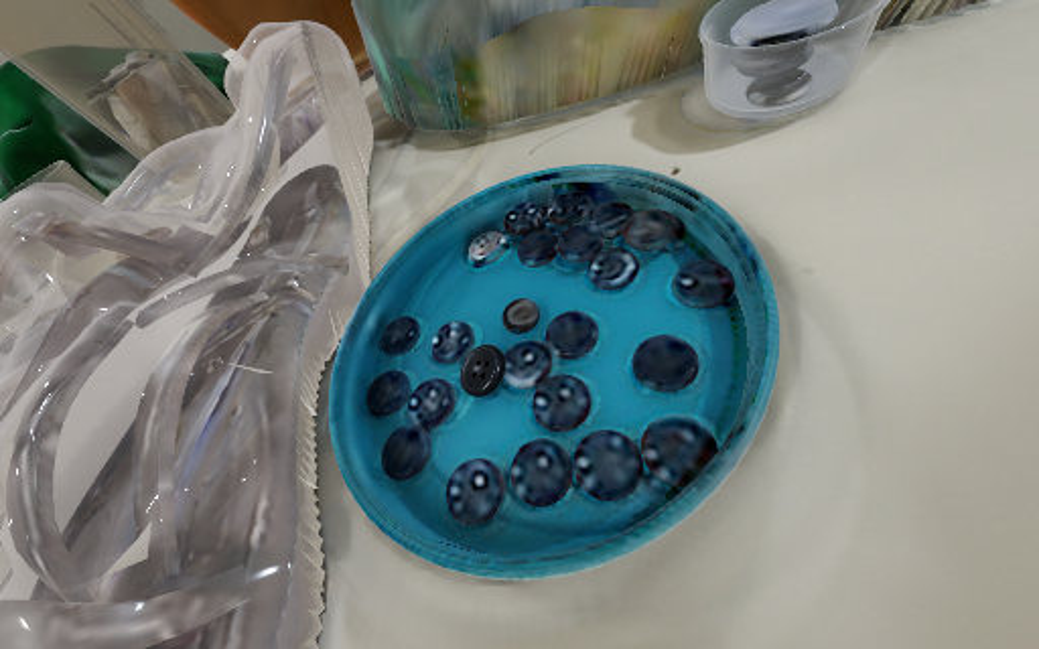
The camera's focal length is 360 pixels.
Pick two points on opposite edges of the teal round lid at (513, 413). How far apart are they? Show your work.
Actual size ≈ 9.7 cm
Opposite edges: (389, 538), (721, 207)
Size in the image = √((721 - 389)² + (538 - 207)²) = 469 px
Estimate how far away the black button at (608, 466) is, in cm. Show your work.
Actual size ≈ 1.3 cm
Opposite edges: (608, 429), (608, 500)
Size in the image = 500 - 429 = 71 px
Distance = focal length · actual size / size in the image = 360 · 1.3 / 71 = 6.6 cm
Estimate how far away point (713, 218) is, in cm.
8.2
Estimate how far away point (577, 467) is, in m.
0.070
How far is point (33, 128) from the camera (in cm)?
30.9
